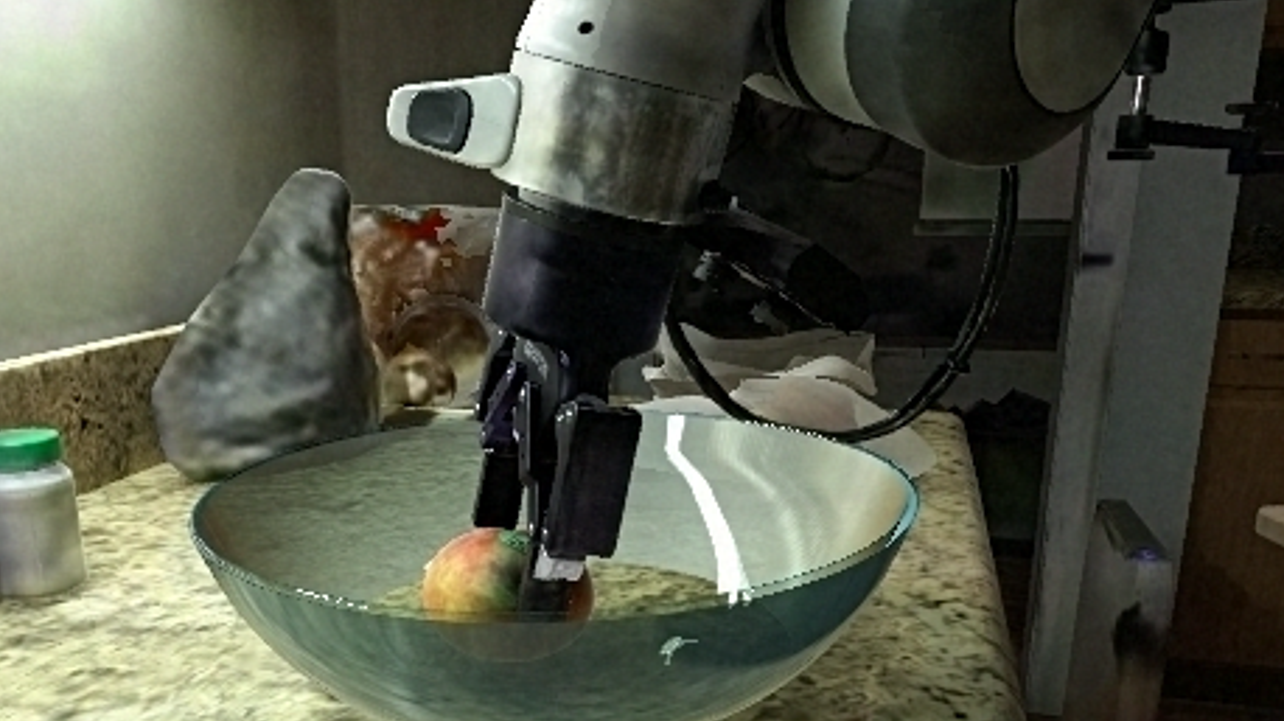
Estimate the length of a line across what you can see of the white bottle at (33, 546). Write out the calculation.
True span ~ 7.2 cm
Edge pixels: (22, 468), (41, 597)
Span in the image = sqrt((41 - 22)**2 + (597 - 468)**2) = 130 px
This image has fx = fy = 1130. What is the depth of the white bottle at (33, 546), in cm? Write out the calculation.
Distance from the camera = focal length * true span / span in the image = 1130 * 7.2 / 130 = 62.6 cm
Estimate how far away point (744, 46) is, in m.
0.423
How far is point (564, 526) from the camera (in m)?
0.424
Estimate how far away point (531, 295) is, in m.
0.433
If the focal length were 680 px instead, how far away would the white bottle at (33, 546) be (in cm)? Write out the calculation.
Distance from the camera = focal length * true span / span in the image = 680 * 7.2 / 130 = 37.7 cm
